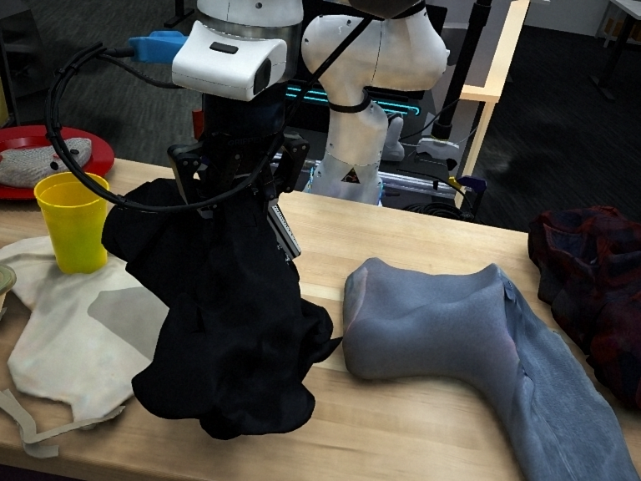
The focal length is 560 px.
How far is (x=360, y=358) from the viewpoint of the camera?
660 mm

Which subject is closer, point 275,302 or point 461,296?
point 275,302

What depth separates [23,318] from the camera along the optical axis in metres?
0.691

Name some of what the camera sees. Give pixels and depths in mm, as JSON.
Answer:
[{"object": "blue jeans", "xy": [414, 338], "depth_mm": 658}, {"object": "black hoodie", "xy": [234, 351], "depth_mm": 492}]

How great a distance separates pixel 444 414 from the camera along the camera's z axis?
662 mm

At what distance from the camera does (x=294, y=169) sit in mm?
566

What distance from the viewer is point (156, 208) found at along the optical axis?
44.2 cm

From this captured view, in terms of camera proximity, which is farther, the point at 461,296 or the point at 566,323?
the point at 566,323

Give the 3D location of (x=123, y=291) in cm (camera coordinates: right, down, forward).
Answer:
(-25.9, 6.6, 72.9)

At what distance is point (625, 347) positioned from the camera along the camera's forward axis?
2.220ft

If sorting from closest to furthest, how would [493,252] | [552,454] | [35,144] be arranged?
1. [552,454]
2. [493,252]
3. [35,144]

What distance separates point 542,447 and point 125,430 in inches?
17.51

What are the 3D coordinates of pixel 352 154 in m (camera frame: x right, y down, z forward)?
(0.060, -0.160, 1.038)

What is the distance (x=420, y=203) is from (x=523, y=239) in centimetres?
30.2

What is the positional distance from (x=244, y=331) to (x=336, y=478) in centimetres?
20.2

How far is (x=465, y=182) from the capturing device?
1.298 m

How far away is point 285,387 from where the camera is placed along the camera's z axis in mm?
515

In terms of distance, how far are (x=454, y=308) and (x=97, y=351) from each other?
0.427 metres
